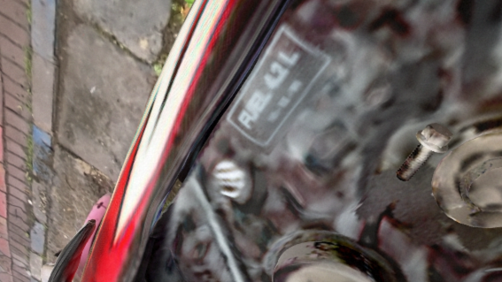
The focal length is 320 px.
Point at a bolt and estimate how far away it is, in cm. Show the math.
Position in the image: (419, 156)
Endpoints: (401, 165), (448, 129)
Size in the image = sqrt((448 - 401)^2 + (165 - 129)^2) = 59 px
True size ≈ 2.5 cm
Distance from the camera = focal length * true size / size in the image = 320 * 2.5 / 59 = 13.6 cm
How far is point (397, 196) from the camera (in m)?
0.158
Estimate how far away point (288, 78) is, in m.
0.135
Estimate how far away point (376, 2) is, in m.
0.119
